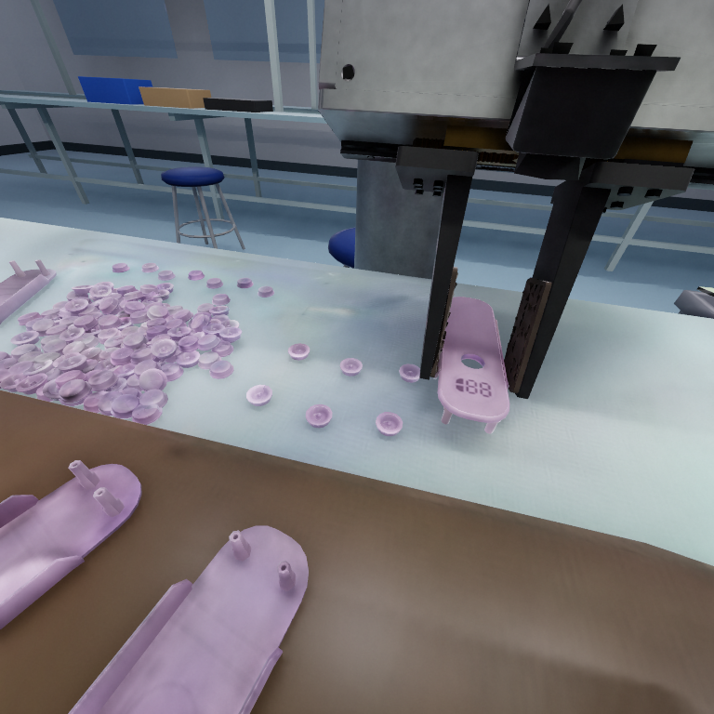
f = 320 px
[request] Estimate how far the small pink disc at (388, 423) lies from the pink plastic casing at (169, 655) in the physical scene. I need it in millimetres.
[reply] about 93 millimeters
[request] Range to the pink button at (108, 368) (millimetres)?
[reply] about 156 millimeters
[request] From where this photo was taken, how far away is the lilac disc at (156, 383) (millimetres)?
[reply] about 145 millimeters
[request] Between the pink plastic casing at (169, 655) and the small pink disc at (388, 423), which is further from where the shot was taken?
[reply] the small pink disc
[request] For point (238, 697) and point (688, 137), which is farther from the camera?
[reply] point (688, 137)
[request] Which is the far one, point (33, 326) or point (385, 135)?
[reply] point (33, 326)
